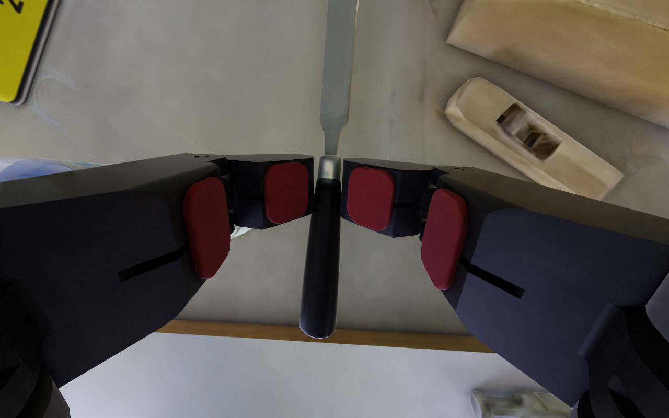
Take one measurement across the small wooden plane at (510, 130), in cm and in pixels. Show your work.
Actual span ≈ 15.7 cm
Opposite edges: (455, 92), (606, 196)
Span in pixels = √((606 − 455)² + (196 − 92)²) = 183 px
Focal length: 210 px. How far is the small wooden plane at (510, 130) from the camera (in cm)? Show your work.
Depth = focal length × actual span / span in pixels = 210 × 15.7 / 183 = 18.0 cm
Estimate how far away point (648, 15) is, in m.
0.126
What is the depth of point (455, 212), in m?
0.067
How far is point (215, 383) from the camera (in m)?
0.234
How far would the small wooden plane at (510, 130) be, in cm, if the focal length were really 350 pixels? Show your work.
Depth = focal length × actual span / span in pixels = 350 × 15.7 / 183 = 30.0 cm
